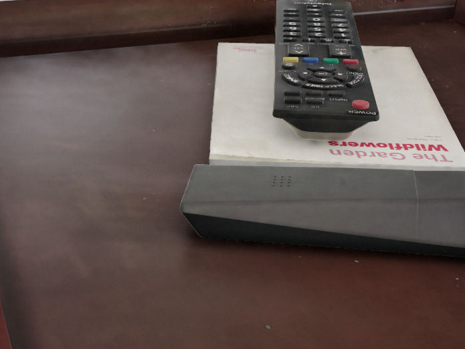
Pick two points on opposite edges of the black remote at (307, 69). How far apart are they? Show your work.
True size ≈ 4.9 cm
Edge pixels: (273, 69), (367, 69)
Size in pixels = 367 - 273 = 94 px
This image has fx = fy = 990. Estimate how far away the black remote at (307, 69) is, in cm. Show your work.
Depth = focal length · true size / size in pixels = 990 · 4.9 / 94 = 51.6 cm
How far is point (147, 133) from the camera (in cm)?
52.0
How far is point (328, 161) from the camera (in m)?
0.47
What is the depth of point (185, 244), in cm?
41.0
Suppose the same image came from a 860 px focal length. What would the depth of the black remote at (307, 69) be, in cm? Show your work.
Depth = focal length · true size / size in pixels = 860 · 4.9 / 94 = 44.8 cm
